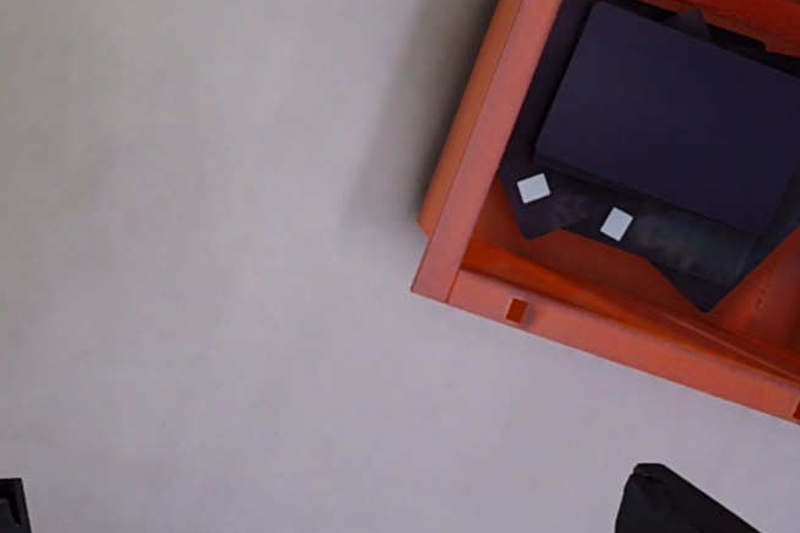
teleop check: sideways distance from claw to the dark navy card at (x=613, y=98), in cm?
Answer: right by 10.3
What's the straight-line gap from fingertip to the surface at (x=664, y=431), in cm? Leave out the unit.
Answer: 30.4
How far does the hand need to go straight ahead to be even with the surface at (x=612, y=20), in cm? Leave out the unit.
Answer: 23.9
How much space is there between your fingertips and the surface at (x=739, y=82), in cm? Leave out the unit.
Answer: 27.8
After a 11 cm push forward along its pointing axis, is the end effector still shy of the dark navy card at (x=613, y=98)? True or false?
Answer: True.
